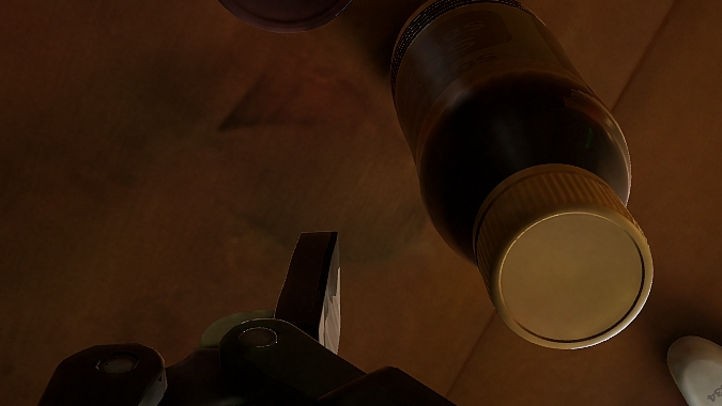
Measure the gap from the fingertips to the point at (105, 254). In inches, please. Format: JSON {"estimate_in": 10.7}
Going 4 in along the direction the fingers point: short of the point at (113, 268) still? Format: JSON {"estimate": true}
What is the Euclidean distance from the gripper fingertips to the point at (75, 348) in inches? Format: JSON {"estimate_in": 12.0}
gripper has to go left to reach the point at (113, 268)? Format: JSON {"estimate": true}
